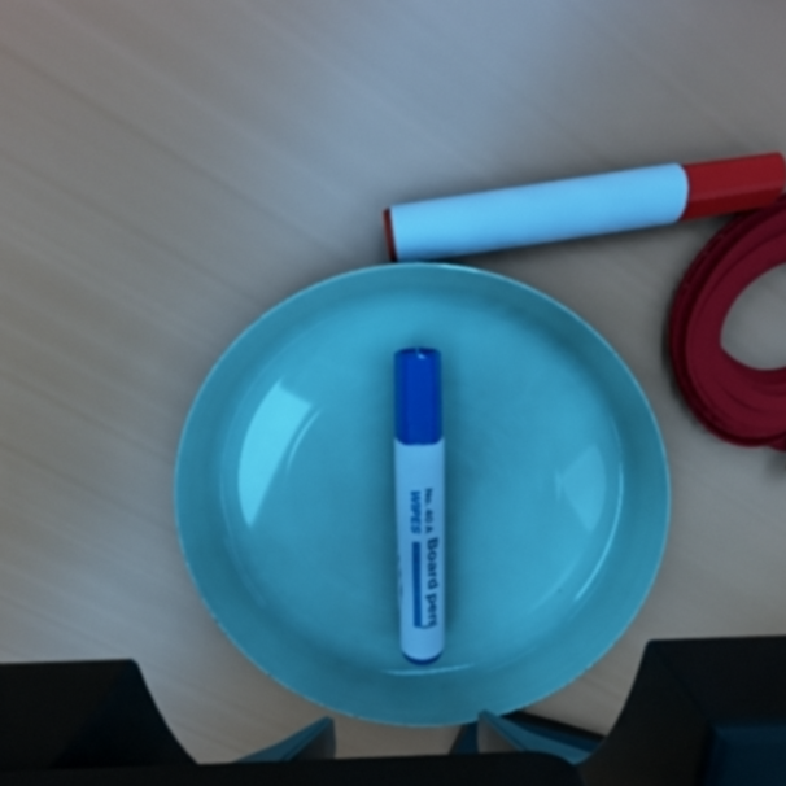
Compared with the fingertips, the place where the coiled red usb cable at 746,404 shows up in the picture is higher.
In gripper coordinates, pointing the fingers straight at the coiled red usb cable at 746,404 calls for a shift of 13 cm right and 8 cm up.
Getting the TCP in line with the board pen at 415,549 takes 0 cm right and 3 cm up.
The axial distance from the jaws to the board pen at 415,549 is 5 cm.
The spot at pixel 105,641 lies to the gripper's left.
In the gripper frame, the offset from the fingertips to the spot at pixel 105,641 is 13 cm left, 4 cm down and 7 cm forward.
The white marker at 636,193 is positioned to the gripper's right.
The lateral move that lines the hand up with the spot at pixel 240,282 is 6 cm left.
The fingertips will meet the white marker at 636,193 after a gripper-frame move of 7 cm right, 15 cm up and 6 cm forward.
